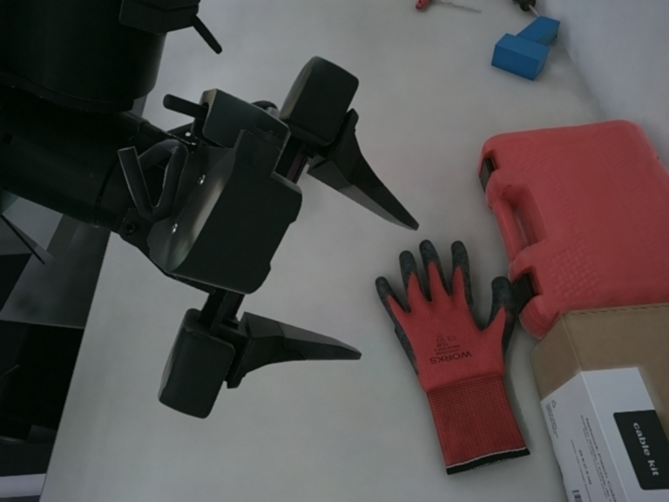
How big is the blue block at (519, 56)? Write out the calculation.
Actual span ~ 8.7 cm
Edge pixels: (494, 48), (544, 65)
Span in the image = sqrt((544 - 494)**2 + (65 - 48)**2) = 53 px
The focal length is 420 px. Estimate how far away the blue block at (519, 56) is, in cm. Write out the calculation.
Depth = focal length * actual span / span in the image = 420 * 8.7 / 53 = 68.9 cm
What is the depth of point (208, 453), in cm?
46.7
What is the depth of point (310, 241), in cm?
60.0
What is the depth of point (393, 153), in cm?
67.2
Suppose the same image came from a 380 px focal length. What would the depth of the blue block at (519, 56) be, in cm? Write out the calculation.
Depth = focal length * actual span / span in the image = 380 * 8.7 / 53 = 62.4 cm
